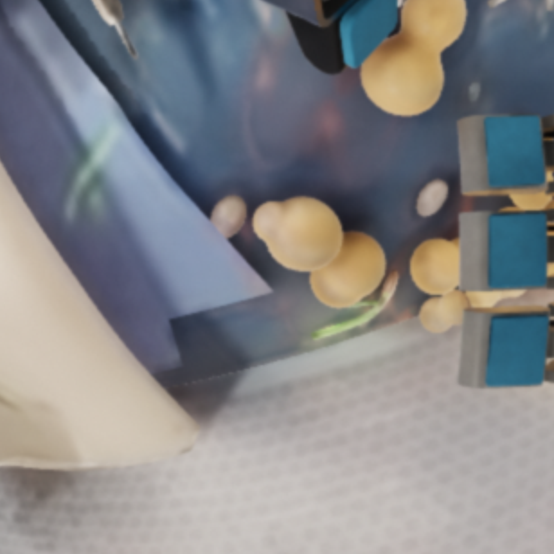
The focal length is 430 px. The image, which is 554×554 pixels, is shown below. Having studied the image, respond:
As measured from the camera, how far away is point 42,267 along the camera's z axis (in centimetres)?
14.9

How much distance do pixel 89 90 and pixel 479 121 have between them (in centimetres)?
12.8

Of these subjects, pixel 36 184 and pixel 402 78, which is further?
pixel 36 184

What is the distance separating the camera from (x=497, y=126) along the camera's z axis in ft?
0.368

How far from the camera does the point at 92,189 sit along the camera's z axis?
153 millimetres

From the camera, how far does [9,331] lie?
0.165 meters

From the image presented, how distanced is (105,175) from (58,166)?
0.019 meters

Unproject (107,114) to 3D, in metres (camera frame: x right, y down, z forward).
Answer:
(-0.060, -0.052, 0.132)

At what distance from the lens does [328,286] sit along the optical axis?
180 mm

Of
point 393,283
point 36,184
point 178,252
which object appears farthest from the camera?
point 393,283

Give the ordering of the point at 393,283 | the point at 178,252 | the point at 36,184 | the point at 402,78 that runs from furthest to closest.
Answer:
1. the point at 393,283
2. the point at 178,252
3. the point at 36,184
4. the point at 402,78

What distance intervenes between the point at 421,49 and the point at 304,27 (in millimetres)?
43

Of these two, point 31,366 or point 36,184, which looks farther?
point 31,366

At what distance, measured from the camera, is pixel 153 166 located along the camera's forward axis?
149 millimetres

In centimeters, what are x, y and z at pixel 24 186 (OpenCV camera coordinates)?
(-10.0, -2.9, 14.8)

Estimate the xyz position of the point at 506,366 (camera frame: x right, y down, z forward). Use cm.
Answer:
(6.7, 3.0, 11.6)

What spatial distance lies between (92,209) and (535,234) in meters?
0.158

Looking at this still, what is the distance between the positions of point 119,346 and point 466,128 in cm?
16.9

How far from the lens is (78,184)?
0.494 feet

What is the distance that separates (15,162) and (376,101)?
13.5 cm

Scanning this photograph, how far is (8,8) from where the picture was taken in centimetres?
9.8

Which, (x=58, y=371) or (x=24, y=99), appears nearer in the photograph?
(x=24, y=99)

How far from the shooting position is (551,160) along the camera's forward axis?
0.378ft
